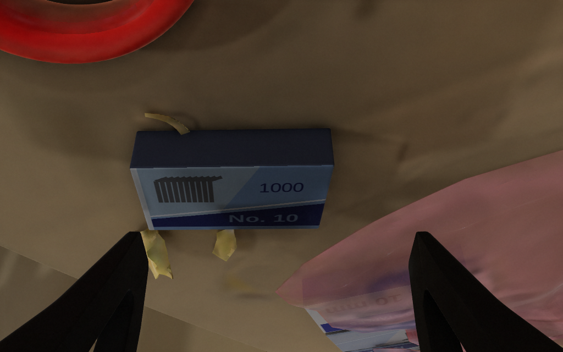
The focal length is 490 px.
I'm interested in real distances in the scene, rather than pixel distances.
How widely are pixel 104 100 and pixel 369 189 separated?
0.09 m

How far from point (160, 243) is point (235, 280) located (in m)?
0.06

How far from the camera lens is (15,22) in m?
0.09

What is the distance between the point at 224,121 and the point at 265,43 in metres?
0.03

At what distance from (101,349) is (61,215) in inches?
2.73

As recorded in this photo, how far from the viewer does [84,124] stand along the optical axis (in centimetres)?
13.2

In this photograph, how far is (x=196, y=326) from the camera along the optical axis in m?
0.59

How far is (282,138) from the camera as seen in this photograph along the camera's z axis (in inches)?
5.18

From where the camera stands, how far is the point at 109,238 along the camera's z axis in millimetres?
185

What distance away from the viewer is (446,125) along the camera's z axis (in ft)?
0.45

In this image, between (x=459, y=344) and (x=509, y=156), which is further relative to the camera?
(x=509, y=156)

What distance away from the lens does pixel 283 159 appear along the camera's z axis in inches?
5.02

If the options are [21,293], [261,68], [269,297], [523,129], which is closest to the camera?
[261,68]

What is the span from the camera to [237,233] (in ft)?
0.60

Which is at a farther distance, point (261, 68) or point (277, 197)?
point (277, 197)

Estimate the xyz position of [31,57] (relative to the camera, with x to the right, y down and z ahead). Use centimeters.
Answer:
(-5.0, -2.3, 9.7)

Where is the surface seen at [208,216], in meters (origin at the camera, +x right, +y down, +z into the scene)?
(-0.022, 0.012, 0.146)
